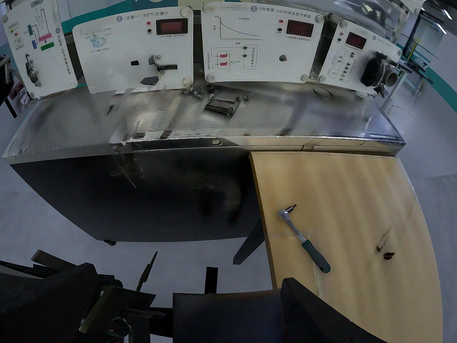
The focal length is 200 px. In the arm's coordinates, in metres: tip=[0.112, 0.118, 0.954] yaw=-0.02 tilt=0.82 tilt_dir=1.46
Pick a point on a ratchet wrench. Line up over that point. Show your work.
Ratchet wrench: at (324, 265)
Spot straight below the gripper: (205, 292)
Offset right in the image ≈ 0.223 m
Offset up in the image ≈ 0.035 m
Image right, in the arm's axes = (cos(yaw), sin(yaw)) = (cos(-0.02), sin(-0.02)) = (1.000, -0.020)
Image up, in the arm's axes = (-sin(yaw), cos(yaw)) = (0.020, 1.000)
Move = offset right × image right + offset up × image up = 0.223 × (1.000, -0.020) + 0.035 × (0.020, 1.000) = (0.224, 0.031) m
Goal = tip + move = (0.112, 0.118) + (0.224, 0.031) = (0.336, 0.149) m
Distance to move = √(0.224² + 0.031²) = 0.226 m
Lined up to begin with (within 0.02 m)? 0.226 ≥ 0.02, so no
